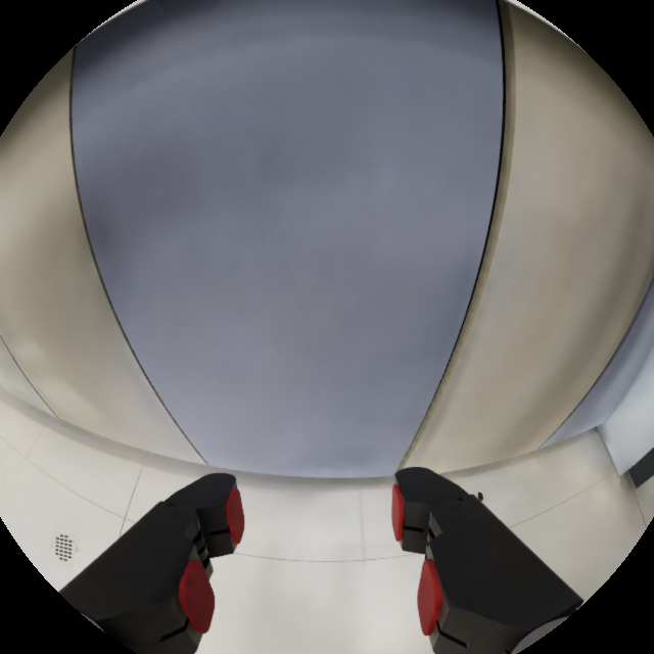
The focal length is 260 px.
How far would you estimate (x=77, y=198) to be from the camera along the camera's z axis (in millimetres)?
170

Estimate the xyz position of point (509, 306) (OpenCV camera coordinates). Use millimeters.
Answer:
(203, -23, 241)

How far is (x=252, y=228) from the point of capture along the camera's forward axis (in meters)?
0.207

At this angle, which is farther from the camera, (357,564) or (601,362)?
(357,564)

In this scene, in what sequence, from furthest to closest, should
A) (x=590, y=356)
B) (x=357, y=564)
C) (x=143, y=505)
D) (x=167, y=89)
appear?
1. (x=143, y=505)
2. (x=357, y=564)
3. (x=590, y=356)
4. (x=167, y=89)

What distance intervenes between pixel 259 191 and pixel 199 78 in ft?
0.400

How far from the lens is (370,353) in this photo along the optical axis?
0.286m

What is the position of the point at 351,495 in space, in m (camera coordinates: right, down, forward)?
(0.057, 0.402, 0.532)

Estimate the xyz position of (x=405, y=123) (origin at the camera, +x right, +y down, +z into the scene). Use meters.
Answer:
(0.060, -0.157, 0.152)

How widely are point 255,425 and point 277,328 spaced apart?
201 mm

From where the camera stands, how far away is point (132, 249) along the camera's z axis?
0.213m

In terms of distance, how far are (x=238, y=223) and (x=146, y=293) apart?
14.4 centimetres

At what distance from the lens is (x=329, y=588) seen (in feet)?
1.128

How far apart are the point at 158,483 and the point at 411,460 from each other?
636 millimetres

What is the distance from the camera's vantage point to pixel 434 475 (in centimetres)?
13.6

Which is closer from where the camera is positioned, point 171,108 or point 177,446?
point 171,108

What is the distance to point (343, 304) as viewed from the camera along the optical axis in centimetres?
25.0

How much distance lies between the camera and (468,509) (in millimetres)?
89

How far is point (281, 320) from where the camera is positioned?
263mm

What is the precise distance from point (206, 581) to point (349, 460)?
420 mm

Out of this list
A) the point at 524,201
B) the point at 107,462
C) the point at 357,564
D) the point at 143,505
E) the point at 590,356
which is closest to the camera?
the point at 524,201

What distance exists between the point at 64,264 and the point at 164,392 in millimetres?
249

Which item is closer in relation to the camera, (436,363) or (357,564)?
(436,363)
